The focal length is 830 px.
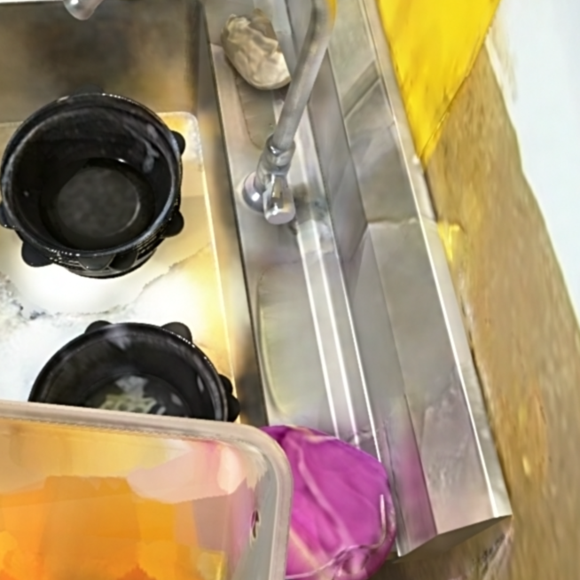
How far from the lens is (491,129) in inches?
19.58

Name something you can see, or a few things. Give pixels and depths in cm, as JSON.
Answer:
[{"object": "round black container", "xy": [148, 183], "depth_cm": 95.9}, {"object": "beige rag", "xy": [262, 45], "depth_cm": 77.8}]

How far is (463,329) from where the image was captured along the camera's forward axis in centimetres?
55.9

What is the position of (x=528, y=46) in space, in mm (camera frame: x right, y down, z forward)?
(123, -126, 448)

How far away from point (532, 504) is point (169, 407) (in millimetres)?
466

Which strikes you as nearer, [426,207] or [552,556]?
[552,556]

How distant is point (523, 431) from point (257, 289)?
28.9 cm

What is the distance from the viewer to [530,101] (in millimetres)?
449

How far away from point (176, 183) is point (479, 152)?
1.461ft

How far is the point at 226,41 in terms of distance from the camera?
2.604ft

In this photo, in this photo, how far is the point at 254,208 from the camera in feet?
2.437

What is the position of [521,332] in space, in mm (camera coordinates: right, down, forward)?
(131, 24, 477)

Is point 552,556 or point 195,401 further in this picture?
point 195,401

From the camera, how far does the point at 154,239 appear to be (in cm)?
90.3

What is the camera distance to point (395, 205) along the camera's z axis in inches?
24.38

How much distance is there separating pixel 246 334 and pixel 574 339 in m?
0.352

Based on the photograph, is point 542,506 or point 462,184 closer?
point 542,506

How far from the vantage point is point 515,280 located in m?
0.480
